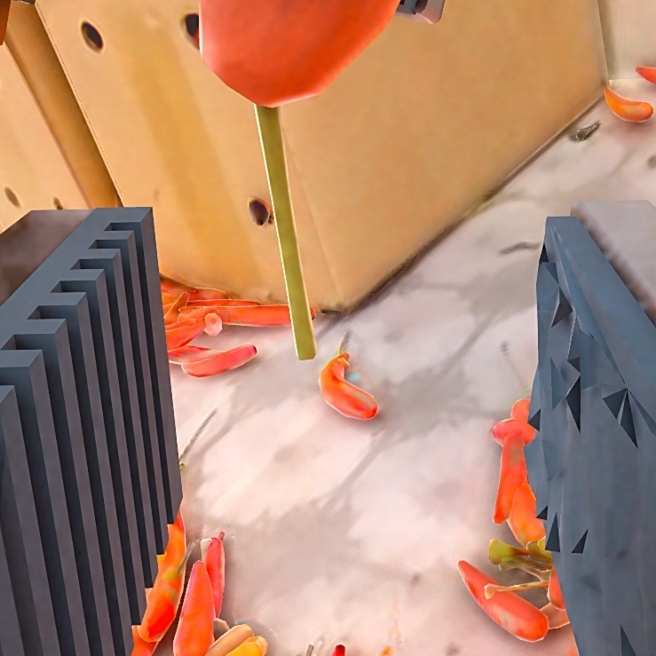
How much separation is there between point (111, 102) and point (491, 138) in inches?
8.06

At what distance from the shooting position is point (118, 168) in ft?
1.81

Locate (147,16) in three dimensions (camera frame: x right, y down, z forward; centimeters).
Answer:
(-8.1, -14.1, 45.9)

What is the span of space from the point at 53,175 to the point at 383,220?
8.28 inches

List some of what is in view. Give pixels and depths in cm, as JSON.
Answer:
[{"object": "red chili", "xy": [193, 622], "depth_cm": 33.3}]

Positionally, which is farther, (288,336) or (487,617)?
(288,336)

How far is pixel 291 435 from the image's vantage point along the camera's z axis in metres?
0.43

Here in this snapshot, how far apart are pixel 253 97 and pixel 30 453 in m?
0.04

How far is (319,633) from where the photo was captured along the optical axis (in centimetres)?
32.8

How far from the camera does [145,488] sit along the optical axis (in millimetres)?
68

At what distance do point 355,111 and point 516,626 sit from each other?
0.881 ft

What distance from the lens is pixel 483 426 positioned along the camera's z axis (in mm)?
389

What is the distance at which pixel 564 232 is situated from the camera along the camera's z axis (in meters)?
0.07

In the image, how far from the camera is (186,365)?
0.50m

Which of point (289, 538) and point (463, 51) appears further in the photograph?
point (463, 51)

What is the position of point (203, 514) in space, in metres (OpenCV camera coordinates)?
(-0.050, 0.075, 0.404)

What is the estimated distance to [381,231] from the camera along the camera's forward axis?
0.51 m

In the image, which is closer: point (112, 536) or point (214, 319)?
point (112, 536)
